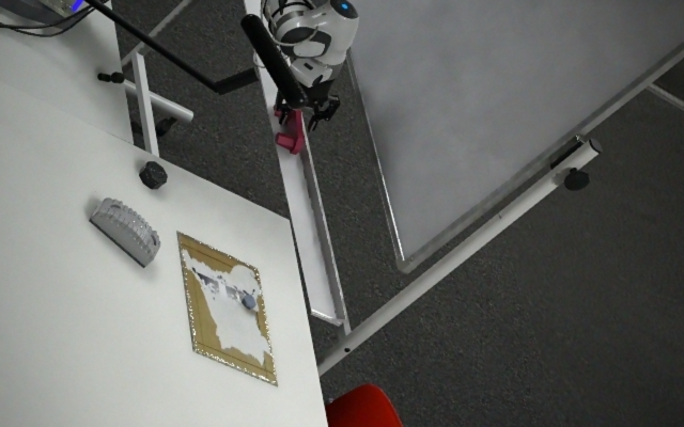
Question: Looking at this photo, what's the depth of the spot at (423, 99)? In m, please. Digits only.
Answer: 4.24

Question: Looking at this photo, what's the depth of the brown board at (226, 343)? In m, please. Digits only.
Answer: 3.77

Question: Looking at this photo, what's the depth of the grey arched block at (126, 238)? In m, please. Digits only.
Answer: 3.70

Question: Looking at this photo, what's the depth of the red bracket at (296, 120)? In m, please. Digits only.
Answer: 4.49

